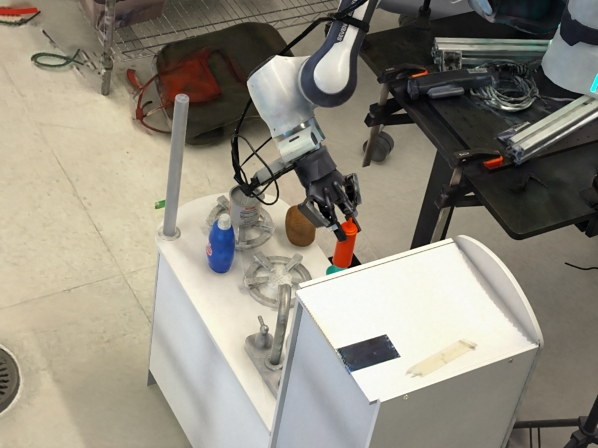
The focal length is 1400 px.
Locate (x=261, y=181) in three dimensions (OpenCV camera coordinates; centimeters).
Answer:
(-6.8, -7.9, 258.6)

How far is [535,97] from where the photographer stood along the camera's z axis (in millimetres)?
2706

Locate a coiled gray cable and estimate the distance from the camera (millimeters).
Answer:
[493,98], 2679 millimeters

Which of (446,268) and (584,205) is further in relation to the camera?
(584,205)

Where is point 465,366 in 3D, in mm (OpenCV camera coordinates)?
(253, 217, 2127)

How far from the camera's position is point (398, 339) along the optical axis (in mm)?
2148

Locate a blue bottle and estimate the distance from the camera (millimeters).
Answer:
(219, 263), 2696 millimeters

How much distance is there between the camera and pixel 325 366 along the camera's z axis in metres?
2.219

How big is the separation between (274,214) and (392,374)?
2.708 ft

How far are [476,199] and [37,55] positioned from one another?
1.622 metres

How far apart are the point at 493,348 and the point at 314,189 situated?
546 mm

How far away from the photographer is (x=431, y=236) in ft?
9.413

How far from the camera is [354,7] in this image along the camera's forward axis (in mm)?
2423

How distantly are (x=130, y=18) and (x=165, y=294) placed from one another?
1.140 m

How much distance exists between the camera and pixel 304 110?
2.543m

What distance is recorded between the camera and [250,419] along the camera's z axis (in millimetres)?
2556

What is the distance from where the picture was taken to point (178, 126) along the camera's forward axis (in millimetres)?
2563

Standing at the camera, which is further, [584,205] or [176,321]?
[176,321]

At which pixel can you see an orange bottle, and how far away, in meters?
(344, 249), 2.606 meters

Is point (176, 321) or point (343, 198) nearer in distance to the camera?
point (343, 198)
